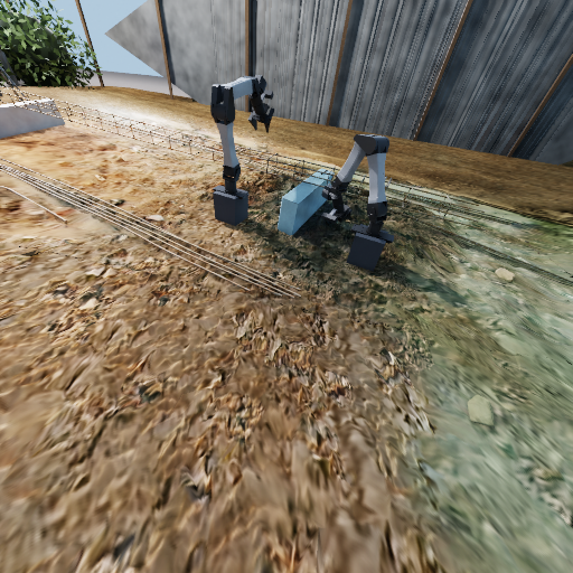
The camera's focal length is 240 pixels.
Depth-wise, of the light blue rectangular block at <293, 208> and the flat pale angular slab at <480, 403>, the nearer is the flat pale angular slab.
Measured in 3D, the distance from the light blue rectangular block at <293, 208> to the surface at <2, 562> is 133.0 centimetres.
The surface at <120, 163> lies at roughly 191.8 centimetres from the camera.
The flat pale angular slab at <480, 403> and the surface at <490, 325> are 42.8 centimetres apart.
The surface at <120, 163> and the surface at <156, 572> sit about 237.1 centimetres from each other.
